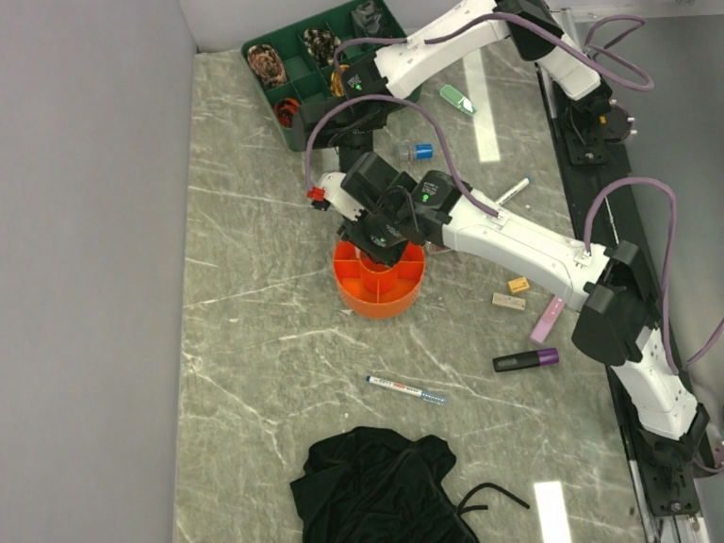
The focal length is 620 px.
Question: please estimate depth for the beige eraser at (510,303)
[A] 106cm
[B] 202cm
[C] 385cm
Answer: A

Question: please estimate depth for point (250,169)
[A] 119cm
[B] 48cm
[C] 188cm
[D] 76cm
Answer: A

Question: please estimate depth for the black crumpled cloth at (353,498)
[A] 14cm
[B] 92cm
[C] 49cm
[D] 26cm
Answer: B

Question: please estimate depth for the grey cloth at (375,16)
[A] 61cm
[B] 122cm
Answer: B

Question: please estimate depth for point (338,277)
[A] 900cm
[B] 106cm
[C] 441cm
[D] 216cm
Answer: B

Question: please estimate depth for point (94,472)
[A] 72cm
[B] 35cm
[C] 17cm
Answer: A

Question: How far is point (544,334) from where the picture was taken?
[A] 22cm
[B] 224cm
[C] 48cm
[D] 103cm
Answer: D

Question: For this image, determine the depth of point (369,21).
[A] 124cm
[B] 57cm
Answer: A

